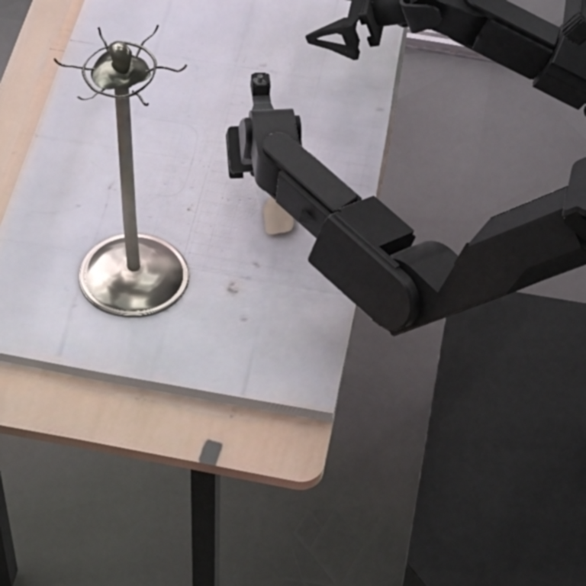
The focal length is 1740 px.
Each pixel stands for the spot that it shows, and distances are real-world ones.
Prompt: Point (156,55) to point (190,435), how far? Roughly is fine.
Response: Approx. 2 feet

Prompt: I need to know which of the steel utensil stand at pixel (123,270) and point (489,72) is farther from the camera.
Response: Point (489,72)

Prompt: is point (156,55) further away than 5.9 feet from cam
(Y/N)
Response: Y

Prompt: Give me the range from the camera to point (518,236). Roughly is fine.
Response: Approx. 7 feet

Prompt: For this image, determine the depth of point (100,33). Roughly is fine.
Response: Approx. 7 feet

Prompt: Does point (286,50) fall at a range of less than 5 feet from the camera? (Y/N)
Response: N

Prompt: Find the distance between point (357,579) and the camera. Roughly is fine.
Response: Approx. 9 feet

